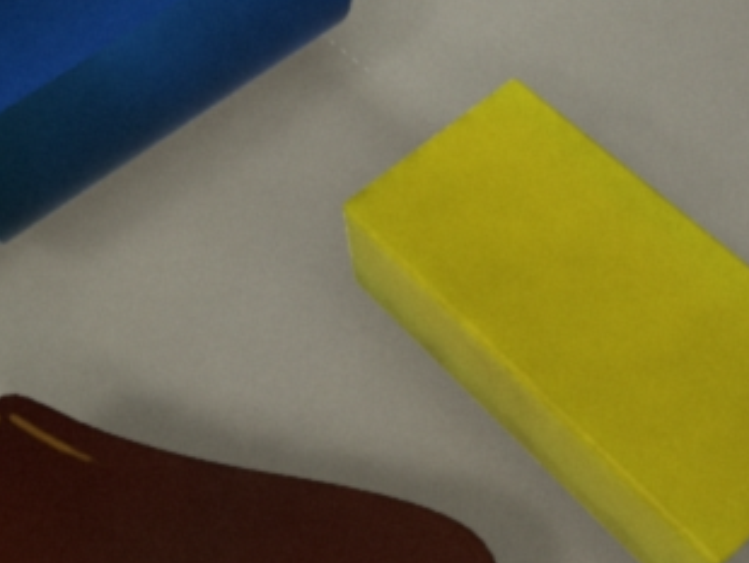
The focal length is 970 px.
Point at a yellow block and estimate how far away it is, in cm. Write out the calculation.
Position in the image: (675, 346)
Endpoints: (499, 422), (697, 222)
Apparent size = sqrt((697 - 499)^2 + (422 - 222)^2) = 281 px
True size ≈ 3.2 cm
Depth = focal length * true size / apparent size = 970 * 3.2 / 281 = 11.0 cm
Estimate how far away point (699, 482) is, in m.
0.099
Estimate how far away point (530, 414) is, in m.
0.110
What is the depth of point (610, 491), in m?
0.105
